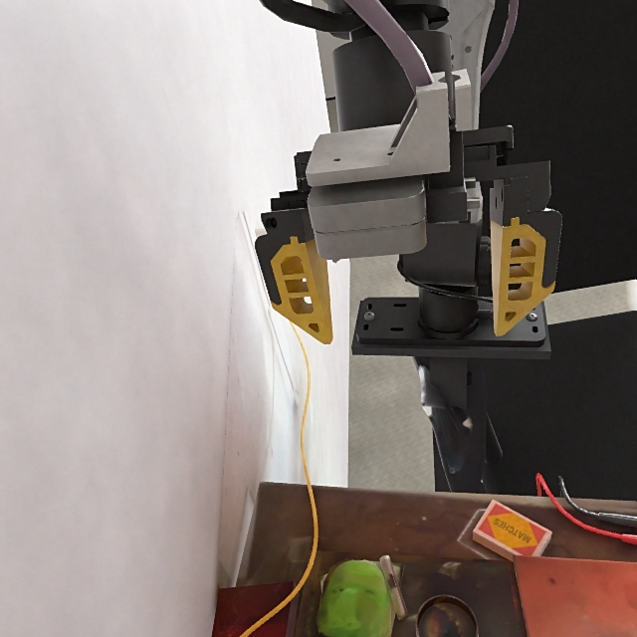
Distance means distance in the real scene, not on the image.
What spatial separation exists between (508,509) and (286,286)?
311 millimetres

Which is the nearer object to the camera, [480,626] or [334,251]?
[334,251]

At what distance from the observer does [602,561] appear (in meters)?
0.444

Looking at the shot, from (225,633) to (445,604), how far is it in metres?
0.164

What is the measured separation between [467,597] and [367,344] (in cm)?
29.0

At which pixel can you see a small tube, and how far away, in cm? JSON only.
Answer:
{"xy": [394, 583], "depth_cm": 44.9}

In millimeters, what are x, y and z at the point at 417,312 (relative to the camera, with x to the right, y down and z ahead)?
(112, -7, 679)

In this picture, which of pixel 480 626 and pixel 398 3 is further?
pixel 480 626

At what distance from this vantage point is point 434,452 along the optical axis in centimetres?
80.5

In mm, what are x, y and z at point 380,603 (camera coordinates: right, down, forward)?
(46, 210, 440)

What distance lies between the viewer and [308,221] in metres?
0.296

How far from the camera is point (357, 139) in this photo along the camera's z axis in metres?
0.235

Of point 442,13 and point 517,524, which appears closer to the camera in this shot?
point 442,13

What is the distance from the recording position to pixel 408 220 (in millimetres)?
210

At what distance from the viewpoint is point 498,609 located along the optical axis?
0.435 meters

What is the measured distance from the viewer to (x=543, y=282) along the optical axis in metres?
0.281

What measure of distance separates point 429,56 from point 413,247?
0.338 feet

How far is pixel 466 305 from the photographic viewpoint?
0.616 meters

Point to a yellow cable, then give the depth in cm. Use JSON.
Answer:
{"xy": [307, 574], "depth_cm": 44.4}
